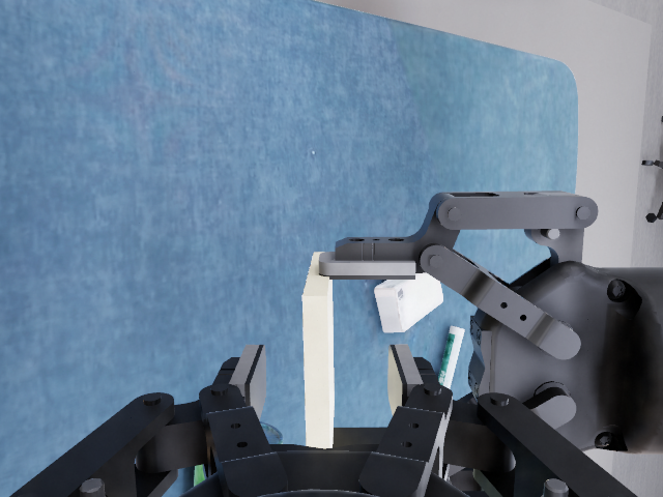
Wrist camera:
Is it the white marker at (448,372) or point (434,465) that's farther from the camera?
The white marker at (448,372).
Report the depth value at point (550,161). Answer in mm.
812 mm.
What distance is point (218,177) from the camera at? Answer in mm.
434 mm.
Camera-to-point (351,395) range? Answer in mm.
575 mm.
